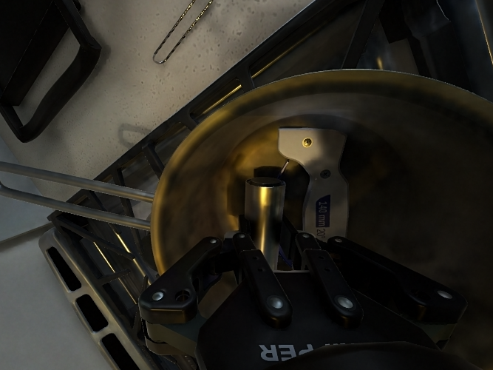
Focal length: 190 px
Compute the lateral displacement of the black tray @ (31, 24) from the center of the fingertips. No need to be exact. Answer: left: 11 inches
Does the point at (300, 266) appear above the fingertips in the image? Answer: no
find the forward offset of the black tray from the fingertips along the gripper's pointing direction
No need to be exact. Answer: 6 inches
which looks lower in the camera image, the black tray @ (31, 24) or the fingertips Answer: the fingertips
